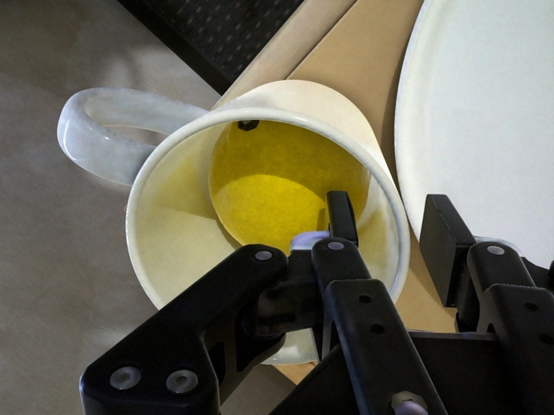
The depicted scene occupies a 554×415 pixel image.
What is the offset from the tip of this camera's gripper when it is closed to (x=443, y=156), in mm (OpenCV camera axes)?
(42, -27, 61)

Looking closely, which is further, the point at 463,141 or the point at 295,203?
the point at 463,141

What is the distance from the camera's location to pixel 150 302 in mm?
411

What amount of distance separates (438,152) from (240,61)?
77.2cm

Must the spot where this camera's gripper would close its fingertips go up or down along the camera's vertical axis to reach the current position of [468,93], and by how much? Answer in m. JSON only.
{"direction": "up", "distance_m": 0.054}

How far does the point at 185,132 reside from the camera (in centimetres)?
14.6

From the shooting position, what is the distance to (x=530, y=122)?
22.1cm

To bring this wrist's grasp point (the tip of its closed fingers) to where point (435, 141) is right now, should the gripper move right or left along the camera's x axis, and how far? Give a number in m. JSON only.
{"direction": "right", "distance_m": 0.037}

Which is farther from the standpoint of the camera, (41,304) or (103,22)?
(103,22)

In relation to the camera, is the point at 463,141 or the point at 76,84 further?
the point at 76,84

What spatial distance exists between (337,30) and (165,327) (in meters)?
0.17

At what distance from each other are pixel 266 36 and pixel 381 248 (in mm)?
814

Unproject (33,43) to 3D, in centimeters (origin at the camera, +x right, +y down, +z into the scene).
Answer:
(-27.4, -18.5, 55.5)

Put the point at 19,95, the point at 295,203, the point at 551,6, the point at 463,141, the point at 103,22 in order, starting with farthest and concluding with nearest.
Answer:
the point at 103,22, the point at 19,95, the point at 463,141, the point at 551,6, the point at 295,203

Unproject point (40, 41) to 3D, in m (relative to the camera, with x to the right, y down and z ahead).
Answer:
(-0.272, -0.192, 0.569)

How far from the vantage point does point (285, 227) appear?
187 millimetres

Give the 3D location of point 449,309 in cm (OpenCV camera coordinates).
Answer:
(9.6, 5.7, 27.3)

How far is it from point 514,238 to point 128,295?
289 millimetres

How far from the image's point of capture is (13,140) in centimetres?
42.7

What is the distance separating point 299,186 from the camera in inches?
7.09

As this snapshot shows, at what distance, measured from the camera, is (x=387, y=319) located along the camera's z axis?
0.09 meters

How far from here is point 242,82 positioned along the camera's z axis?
0.27 metres

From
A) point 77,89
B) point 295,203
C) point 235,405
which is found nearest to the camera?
point 295,203

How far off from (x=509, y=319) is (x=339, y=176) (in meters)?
0.10

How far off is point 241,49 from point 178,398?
92.1 centimetres

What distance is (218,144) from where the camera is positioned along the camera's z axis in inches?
7.76

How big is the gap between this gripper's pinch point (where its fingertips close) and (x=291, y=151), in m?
0.04
